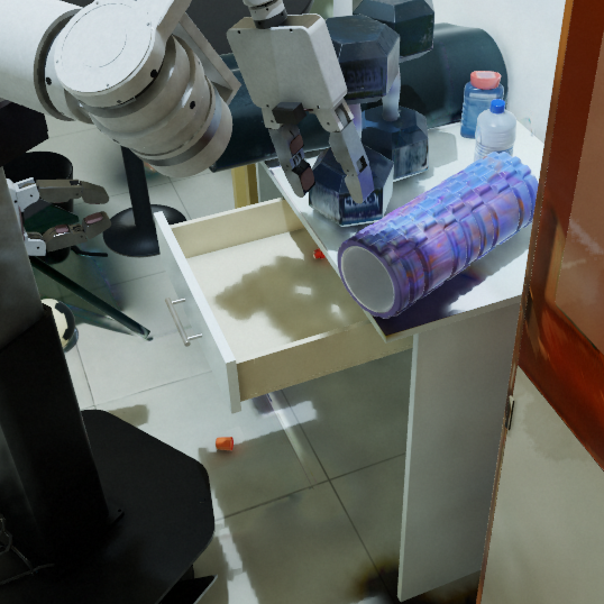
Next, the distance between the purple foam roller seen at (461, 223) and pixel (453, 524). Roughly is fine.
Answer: approx 0.7 metres
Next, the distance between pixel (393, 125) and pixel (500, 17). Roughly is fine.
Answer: approx 0.4 metres
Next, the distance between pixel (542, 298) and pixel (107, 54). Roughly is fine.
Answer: approx 0.6 metres
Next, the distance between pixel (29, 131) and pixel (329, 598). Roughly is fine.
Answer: approx 1.2 metres
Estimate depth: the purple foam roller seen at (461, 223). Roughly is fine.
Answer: Maybe 1.4 metres.
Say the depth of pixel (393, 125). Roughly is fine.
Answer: Roughly 1.6 metres.
